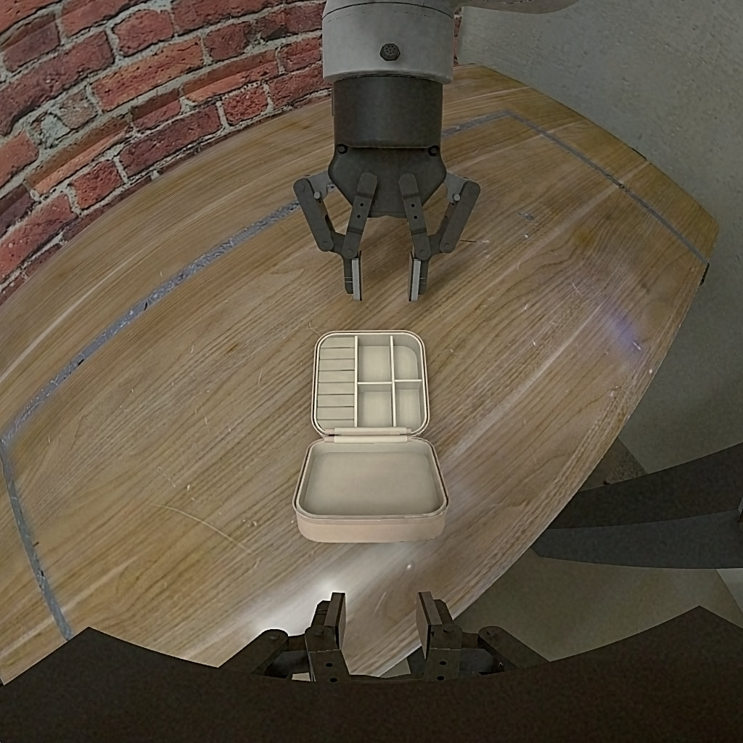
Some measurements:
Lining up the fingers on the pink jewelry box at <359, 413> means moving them 16mm to the left and 106mm up.
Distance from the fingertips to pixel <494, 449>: 193mm.
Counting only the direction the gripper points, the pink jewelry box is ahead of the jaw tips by 152mm.
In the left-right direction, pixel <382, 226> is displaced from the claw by 9mm to the right.
